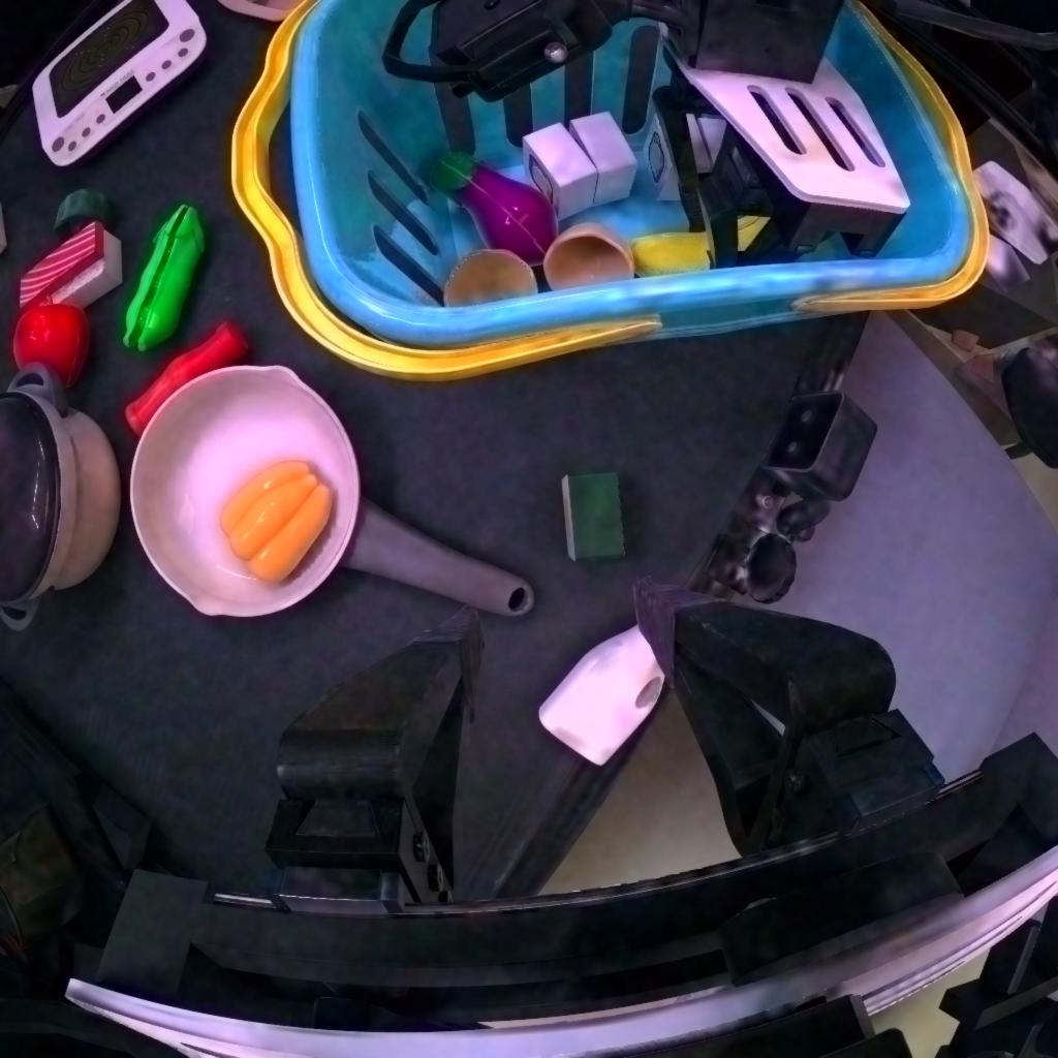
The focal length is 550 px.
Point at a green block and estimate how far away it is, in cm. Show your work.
Location: (585, 497)
Edges: (589, 472), (596, 558)
Size in the image = √((596 - 589)² + (558 - 472)²) = 86 px
Physical size ≈ 3.6 cm
Distance from the camera = focal length · physical size / size in the image = 550 · 3.6 / 86 = 23.0 cm
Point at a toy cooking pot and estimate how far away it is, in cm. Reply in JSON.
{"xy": [86, 533], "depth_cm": 22.6}
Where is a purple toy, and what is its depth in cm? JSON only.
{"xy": [499, 224], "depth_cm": 22.1}
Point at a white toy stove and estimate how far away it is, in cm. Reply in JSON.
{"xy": [137, 75], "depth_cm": 22.5}
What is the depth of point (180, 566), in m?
0.235
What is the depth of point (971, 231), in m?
0.138
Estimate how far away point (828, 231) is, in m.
0.166
